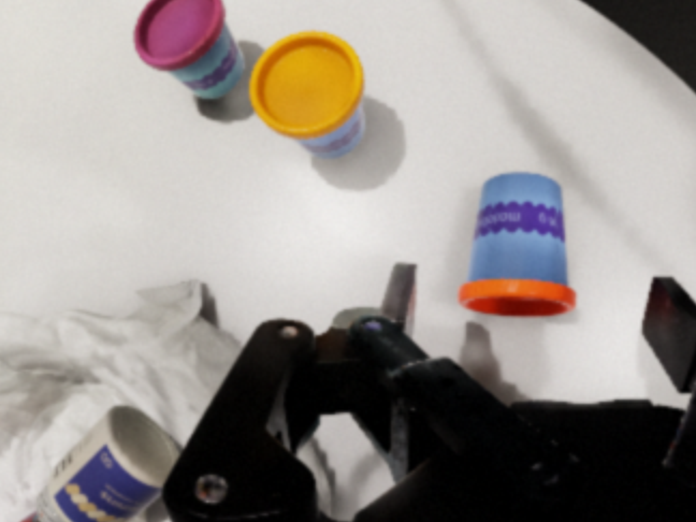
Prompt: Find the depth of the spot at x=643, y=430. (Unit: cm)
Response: 8.1 centimetres

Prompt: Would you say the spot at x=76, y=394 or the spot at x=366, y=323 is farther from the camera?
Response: The spot at x=76, y=394

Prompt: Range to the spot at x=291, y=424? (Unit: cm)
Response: 11.9 centimetres

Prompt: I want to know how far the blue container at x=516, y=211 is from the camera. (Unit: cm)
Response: 20.1 centimetres

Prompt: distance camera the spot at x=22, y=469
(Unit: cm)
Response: 27.3 centimetres

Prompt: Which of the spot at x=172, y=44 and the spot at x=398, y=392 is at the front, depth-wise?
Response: The spot at x=398, y=392

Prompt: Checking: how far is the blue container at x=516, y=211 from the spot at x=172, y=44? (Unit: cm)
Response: 18.3 centimetres

